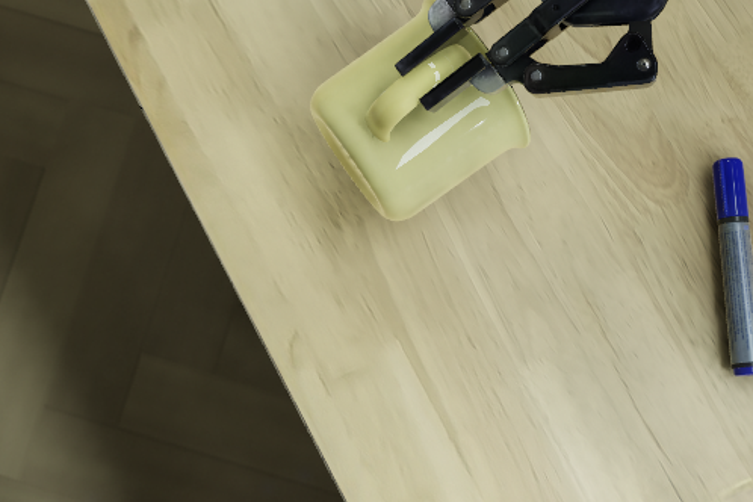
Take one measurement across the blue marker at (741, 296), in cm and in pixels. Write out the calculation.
Real size ≈ 9.3 cm
Endpoints: (734, 216), (749, 376)
Size in pixels = √((749 − 734)² + (376 − 216)²) = 161 px
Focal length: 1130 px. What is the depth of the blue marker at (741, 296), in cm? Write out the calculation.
Depth = focal length × real size ÷ size in pixels = 1130 × 9.3 ÷ 161 = 65.3 cm
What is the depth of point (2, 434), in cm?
133.6
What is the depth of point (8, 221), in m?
1.373
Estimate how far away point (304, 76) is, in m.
0.684
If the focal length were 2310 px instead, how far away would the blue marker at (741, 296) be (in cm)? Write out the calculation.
Depth = focal length × real size ÷ size in pixels = 2310 × 9.3 ÷ 161 = 133.4 cm
